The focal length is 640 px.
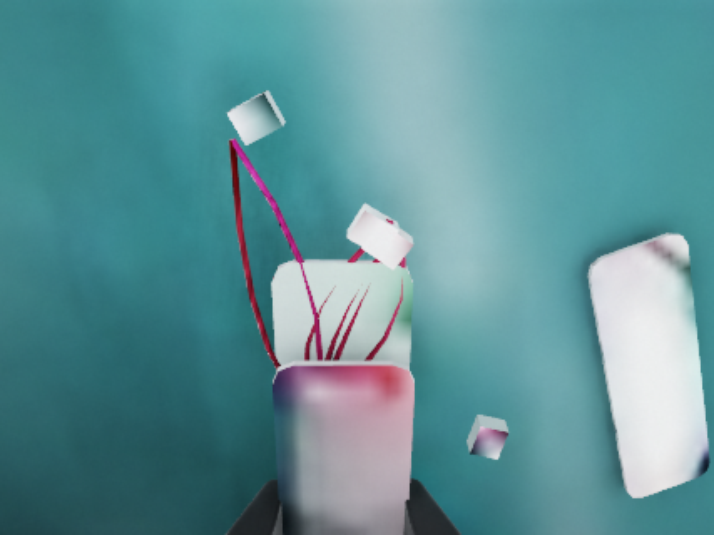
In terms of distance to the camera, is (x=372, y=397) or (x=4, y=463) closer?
(x=372, y=397)

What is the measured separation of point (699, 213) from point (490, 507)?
0.242 feet

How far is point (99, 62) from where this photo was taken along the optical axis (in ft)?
0.309

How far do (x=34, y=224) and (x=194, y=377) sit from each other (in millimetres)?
37

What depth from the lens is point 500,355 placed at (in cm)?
12.3

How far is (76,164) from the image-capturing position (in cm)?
9.9

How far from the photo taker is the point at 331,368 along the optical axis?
84 mm

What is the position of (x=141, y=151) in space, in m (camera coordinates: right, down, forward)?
(-0.034, -0.018, 0.100)

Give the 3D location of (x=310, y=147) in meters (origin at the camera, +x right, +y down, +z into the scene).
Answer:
(-0.008, -0.019, 0.103)

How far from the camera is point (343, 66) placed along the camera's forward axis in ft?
0.326

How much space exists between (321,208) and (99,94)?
3.8cm

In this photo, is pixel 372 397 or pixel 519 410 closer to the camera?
pixel 372 397

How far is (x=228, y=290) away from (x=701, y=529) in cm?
12.5

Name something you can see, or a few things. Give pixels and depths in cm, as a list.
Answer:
- rectangular block (335, 470): 9.1 cm

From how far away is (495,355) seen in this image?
12.3 centimetres

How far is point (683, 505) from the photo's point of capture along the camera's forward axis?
0.146m

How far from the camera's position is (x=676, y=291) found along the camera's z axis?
4.72 inches
